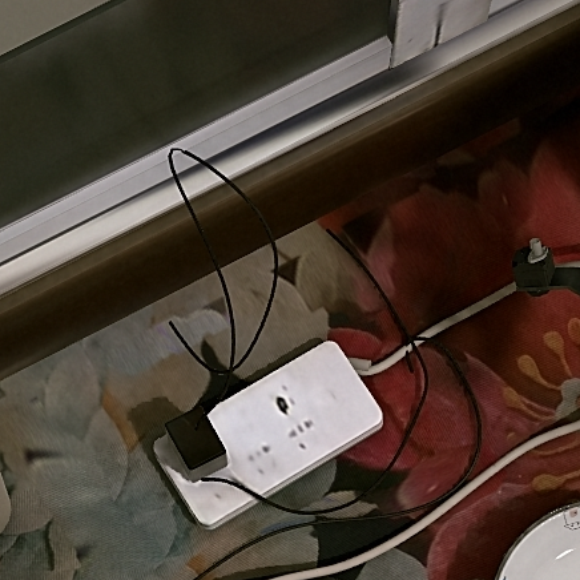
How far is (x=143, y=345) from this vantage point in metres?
2.21

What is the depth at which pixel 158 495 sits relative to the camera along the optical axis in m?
2.17

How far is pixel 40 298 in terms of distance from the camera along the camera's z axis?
2141 mm

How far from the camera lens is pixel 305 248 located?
2.23 m

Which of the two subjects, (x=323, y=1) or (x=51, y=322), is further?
(x=51, y=322)

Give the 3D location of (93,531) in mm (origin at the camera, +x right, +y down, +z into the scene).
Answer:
(-165, 203, 2158)

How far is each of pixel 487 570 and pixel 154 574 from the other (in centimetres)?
27.8

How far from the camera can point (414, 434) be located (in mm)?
2178

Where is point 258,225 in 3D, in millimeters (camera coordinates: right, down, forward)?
(-27, -55, 2218)

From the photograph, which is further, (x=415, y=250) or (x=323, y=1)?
(x=415, y=250)

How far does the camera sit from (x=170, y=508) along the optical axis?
2.16 meters

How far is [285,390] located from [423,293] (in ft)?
0.50

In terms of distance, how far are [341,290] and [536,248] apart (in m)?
0.37

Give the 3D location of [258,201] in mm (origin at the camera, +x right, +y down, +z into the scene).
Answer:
(-27, -75, 2193)

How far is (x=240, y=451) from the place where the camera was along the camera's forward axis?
2.15m

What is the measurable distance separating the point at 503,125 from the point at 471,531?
1.189 ft

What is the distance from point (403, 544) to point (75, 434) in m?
0.29

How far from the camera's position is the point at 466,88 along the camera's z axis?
2204mm

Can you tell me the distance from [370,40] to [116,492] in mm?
434

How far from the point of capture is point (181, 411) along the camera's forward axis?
218.8 centimetres
